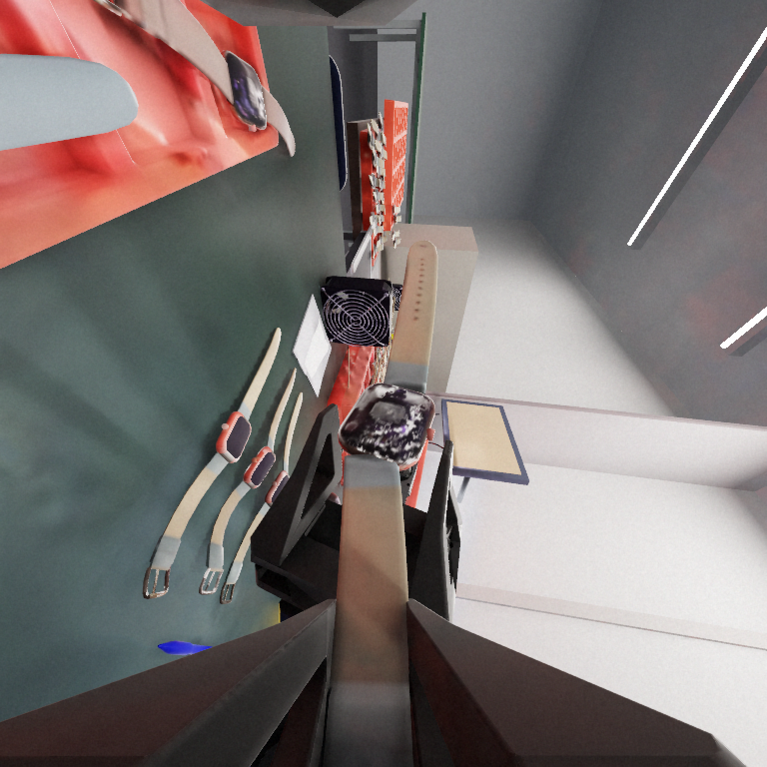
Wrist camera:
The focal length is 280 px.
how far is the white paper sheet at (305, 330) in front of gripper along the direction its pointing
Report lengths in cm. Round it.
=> 32 cm in the pointing direction.
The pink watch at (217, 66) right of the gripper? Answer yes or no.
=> no
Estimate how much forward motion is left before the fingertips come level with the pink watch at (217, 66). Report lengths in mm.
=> 48 mm or so.
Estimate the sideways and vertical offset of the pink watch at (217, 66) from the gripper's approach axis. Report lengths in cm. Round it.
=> You'd move 10 cm left and 27 cm up.
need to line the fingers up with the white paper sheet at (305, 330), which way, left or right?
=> That's left.
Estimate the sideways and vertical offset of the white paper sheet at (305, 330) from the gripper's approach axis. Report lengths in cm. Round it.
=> The gripper should go 12 cm left and 20 cm up.
